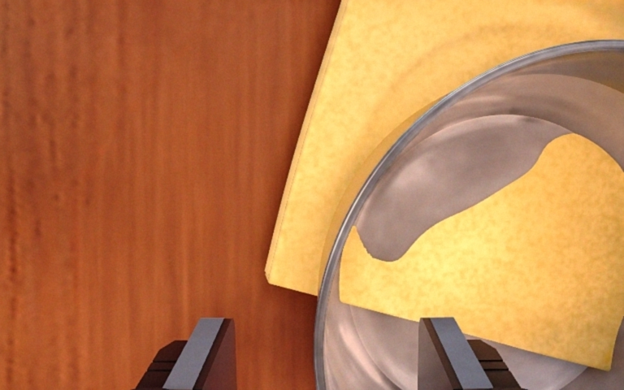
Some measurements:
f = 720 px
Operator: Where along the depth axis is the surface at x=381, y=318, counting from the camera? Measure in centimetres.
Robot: 18.9
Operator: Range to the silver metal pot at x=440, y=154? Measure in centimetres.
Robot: 18.4
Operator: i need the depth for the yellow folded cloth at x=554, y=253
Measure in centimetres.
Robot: 19.4
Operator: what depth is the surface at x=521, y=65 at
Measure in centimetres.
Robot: 13.5
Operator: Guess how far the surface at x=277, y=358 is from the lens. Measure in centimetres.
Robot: 19.3
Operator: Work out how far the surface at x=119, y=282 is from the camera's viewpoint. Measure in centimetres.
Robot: 18.2
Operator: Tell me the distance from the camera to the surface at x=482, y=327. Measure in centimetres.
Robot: 19.4
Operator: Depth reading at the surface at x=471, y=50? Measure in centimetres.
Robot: 18.2
